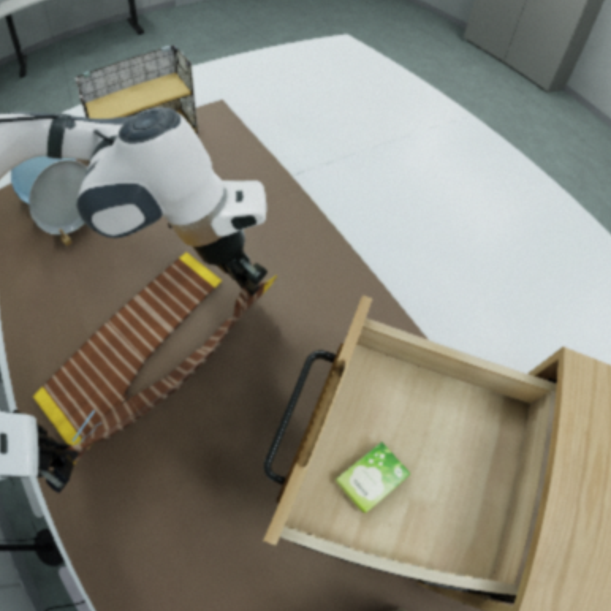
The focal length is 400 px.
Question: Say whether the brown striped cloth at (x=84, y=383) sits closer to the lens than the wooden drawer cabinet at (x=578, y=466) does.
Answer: Nope.

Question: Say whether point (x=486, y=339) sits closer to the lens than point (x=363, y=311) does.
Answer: Nope.

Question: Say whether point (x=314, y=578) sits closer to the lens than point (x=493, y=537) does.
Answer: Nope.

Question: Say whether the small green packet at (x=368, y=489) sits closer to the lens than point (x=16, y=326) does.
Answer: Yep.

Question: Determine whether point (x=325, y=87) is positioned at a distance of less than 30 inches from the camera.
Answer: Nope.

